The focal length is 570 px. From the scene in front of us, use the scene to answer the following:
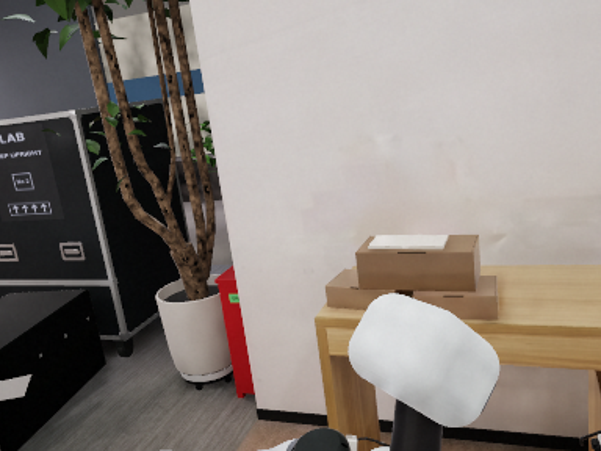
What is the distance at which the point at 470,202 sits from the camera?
6.160 ft

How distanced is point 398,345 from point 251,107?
1513 mm

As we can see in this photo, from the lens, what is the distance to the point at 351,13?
183.4cm

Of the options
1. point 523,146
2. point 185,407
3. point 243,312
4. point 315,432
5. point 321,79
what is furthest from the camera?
point 185,407

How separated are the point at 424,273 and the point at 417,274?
19 mm

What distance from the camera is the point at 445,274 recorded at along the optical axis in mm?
1340

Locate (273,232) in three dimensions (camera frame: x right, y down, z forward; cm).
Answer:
(-10.4, 2.7, 215.1)

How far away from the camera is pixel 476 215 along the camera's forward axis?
1882 mm

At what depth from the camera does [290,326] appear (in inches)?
88.26

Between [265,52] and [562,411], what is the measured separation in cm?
161.1

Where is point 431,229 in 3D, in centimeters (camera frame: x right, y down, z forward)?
(44.7, 1.4, 194.6)

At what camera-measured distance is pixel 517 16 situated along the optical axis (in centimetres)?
168.2

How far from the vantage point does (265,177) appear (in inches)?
82.59

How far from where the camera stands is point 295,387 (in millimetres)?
2316

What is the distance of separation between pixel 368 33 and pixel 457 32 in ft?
0.913

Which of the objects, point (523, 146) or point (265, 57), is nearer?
point (523, 146)

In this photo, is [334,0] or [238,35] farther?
[238,35]
